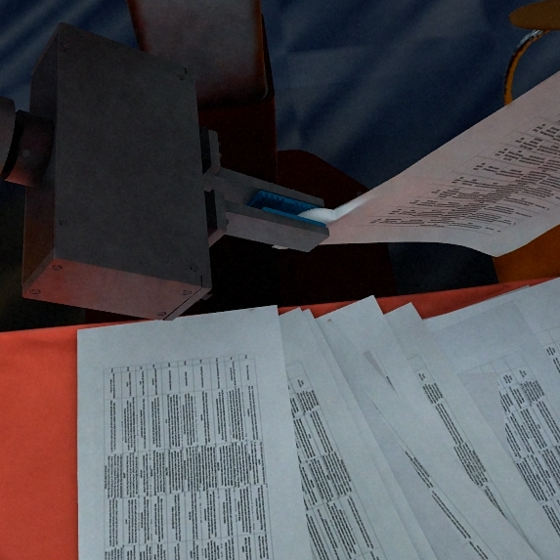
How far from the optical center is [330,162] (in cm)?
182.1

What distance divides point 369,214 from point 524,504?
38.9cm

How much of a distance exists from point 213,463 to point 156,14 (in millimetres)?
429

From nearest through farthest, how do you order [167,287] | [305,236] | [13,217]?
[167,287] → [305,236] → [13,217]

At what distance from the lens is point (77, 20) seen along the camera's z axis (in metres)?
2.03

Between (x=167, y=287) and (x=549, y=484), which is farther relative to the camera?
(x=549, y=484)

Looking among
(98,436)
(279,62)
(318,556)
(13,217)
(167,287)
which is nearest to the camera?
(167,287)

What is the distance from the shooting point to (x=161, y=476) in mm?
784

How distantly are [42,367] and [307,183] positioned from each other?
0.70 meters

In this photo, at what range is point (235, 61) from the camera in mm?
775

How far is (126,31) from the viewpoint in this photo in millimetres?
2011

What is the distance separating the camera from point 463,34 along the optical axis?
6.494ft

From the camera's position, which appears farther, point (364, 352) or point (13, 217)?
point (13, 217)

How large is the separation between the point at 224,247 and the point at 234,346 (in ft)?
0.92

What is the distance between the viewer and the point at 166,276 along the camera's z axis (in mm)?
385

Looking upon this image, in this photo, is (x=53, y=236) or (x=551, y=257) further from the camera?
(x=551, y=257)

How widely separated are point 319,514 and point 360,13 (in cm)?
155.2

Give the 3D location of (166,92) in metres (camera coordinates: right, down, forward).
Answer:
(-0.063, -0.104, 0.440)

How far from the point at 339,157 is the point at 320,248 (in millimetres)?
525

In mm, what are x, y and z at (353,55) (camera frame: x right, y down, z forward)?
(180, -552, 1959)

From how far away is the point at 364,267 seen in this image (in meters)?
1.34

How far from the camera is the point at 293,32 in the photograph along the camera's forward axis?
6.548ft

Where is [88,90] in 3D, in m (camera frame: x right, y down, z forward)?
(-0.099, -0.098, 0.407)
